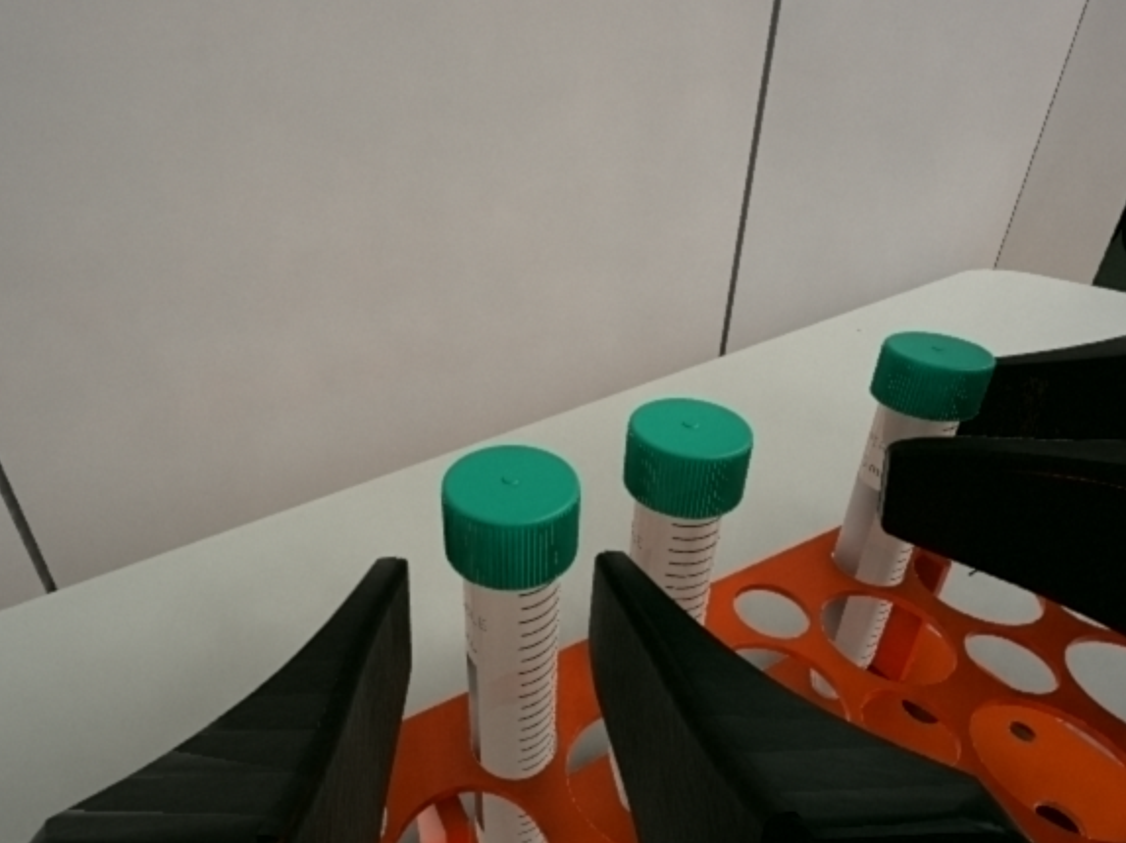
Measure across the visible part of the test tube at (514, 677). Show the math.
True size ~ 1.6 cm
Edges: (466, 677), (556, 677)
Size in pixels = 556 - 466 = 90 px
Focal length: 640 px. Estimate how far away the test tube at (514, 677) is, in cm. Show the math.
Depth = focal length * true size / size in pixels = 640 * 1.6 / 90 = 11.4 cm
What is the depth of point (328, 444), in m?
0.322
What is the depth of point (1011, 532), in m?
0.126
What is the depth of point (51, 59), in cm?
21.1
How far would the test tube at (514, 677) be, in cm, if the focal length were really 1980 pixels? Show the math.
Depth = focal length * true size / size in pixels = 1980 * 1.6 / 90 = 35.2 cm
